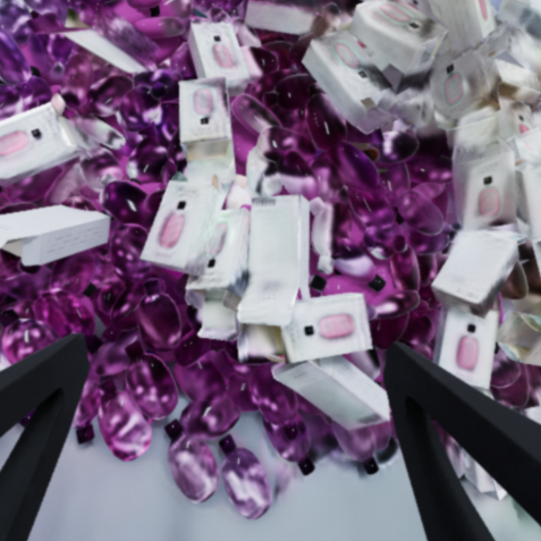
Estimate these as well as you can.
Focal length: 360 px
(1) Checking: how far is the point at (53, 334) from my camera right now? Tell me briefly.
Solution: About 32.9 cm from the camera.
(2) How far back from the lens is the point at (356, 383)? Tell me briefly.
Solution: Around 35.2 cm.
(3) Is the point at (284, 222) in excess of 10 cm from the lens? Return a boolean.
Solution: true
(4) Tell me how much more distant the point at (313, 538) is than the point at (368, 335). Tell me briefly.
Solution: Around 7.5 cm, I think.
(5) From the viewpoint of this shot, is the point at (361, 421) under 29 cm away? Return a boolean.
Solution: false
